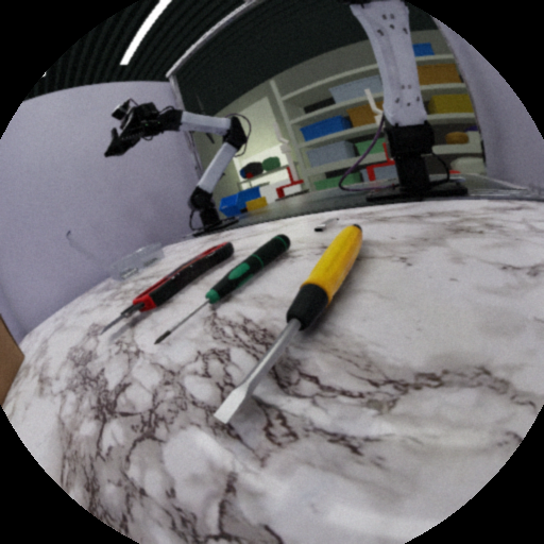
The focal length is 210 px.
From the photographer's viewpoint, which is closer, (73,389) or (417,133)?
(73,389)

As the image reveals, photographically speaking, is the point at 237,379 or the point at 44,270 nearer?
the point at 237,379

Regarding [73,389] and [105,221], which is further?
[105,221]

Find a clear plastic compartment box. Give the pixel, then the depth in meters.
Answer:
[155,251], 0.441 meters

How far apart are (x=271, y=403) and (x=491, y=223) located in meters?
0.23

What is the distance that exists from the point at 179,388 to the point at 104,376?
0.232 feet

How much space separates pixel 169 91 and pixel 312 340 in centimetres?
135.3

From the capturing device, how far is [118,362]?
0.10 m

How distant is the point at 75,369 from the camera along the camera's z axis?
0.10m

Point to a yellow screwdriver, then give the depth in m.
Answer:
[350,237], 0.134 m

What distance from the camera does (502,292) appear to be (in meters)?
0.06

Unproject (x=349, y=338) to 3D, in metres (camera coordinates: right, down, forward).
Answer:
(0.031, 0.027, 0.078)

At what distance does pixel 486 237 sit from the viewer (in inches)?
3.93

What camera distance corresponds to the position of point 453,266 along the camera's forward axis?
91 millimetres

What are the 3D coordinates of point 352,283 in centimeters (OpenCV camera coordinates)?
(4.7, 0.7, 11.6)

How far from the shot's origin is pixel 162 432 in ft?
0.18

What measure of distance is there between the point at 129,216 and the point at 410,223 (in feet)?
3.02

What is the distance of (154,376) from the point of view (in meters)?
0.09

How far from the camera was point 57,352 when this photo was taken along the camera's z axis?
0.14 metres
